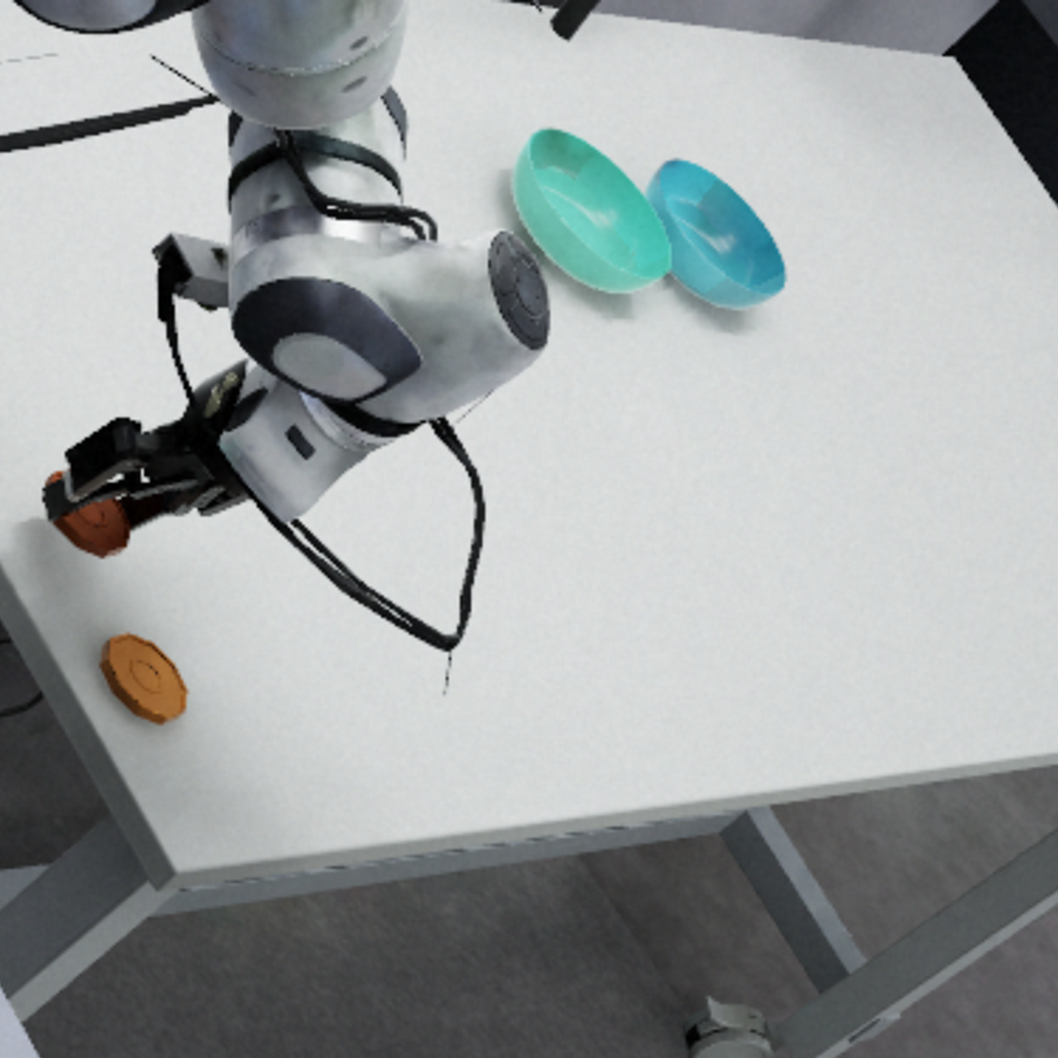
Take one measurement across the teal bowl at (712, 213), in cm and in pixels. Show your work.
True span ≈ 13.4 cm
Edges: (654, 175), (764, 303)
Span in pixels = sqrt((764 - 654)^2 + (303 - 175)^2) = 169 px
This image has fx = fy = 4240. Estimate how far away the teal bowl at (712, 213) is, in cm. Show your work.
Distance = focal length * true span / span in pixels = 4240 * 13.4 / 169 = 336.2 cm
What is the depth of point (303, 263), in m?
2.298
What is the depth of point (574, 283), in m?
3.268
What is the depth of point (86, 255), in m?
2.832
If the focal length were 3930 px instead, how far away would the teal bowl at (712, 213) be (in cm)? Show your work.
Distance = focal length * true span / span in pixels = 3930 * 13.4 / 169 = 311.6 cm
